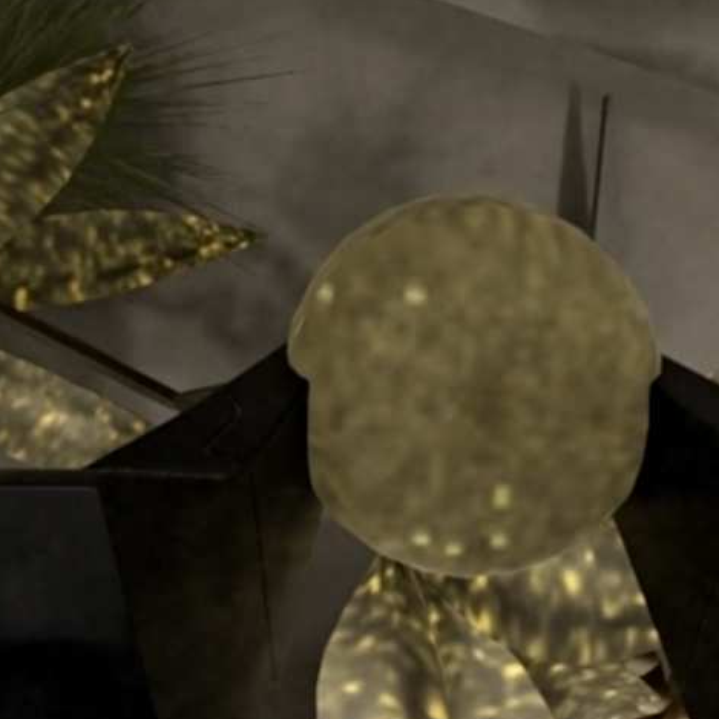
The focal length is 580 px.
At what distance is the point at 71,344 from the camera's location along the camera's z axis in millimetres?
127

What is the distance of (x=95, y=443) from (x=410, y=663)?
0.088 metres

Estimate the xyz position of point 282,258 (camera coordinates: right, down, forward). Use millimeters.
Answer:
(-26, -36, 201)

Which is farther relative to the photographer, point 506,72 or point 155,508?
point 506,72

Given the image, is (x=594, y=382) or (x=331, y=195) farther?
(x=331, y=195)

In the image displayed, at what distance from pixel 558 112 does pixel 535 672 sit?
0.194 meters

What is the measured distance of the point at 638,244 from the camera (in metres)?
0.230

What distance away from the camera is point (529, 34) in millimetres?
208

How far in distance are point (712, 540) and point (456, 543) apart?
3.1 centimetres

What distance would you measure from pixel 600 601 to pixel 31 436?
0.410 ft

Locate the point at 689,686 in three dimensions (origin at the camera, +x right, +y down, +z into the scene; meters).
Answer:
(0.042, 0.040, 0.074)

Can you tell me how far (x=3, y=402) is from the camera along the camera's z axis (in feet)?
0.470

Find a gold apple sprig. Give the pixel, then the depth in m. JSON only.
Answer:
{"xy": [483, 583], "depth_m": 0.102}

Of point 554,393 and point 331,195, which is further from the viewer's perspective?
point 331,195

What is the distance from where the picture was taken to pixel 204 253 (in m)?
0.154

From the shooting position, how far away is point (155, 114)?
187 mm

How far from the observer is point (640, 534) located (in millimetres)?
83

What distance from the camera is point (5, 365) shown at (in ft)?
0.457
